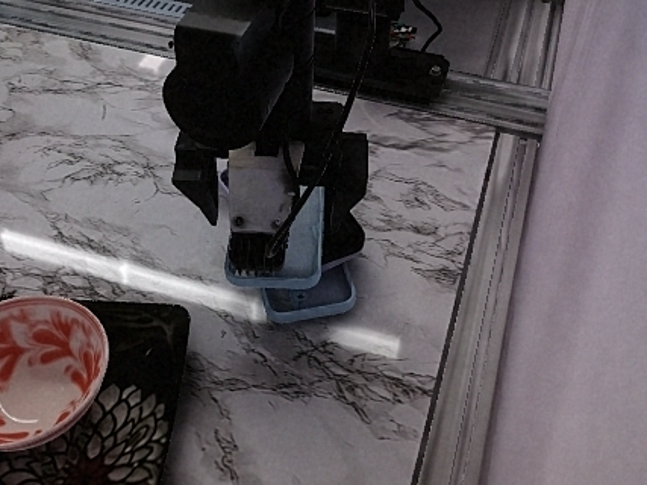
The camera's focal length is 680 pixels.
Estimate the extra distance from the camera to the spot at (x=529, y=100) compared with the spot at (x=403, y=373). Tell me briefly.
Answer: Estimated 255 millimetres.
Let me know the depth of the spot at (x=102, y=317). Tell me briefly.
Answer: Depth: 529 millimetres.
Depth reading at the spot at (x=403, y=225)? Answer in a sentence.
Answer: The depth is 637 millimetres.
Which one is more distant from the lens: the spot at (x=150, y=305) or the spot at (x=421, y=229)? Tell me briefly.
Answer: The spot at (x=421, y=229), I'd say.
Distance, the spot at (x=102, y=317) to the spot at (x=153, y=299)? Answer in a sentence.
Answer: The distance is about 50 millimetres.
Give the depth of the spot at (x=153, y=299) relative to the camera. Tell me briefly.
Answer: Close to 567 millimetres.
